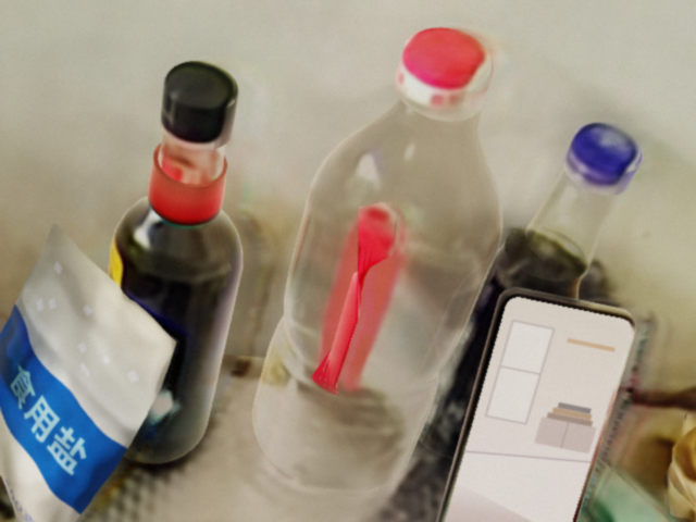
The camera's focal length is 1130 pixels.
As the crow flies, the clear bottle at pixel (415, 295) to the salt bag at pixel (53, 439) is 19.7 cm.
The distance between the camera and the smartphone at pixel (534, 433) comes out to 59.7 cm.
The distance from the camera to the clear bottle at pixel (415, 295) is 52.1 cm.
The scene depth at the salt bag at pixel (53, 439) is 56.1 cm.
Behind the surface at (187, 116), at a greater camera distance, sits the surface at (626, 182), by 7.6 cm.
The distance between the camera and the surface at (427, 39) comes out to 47.7 cm.
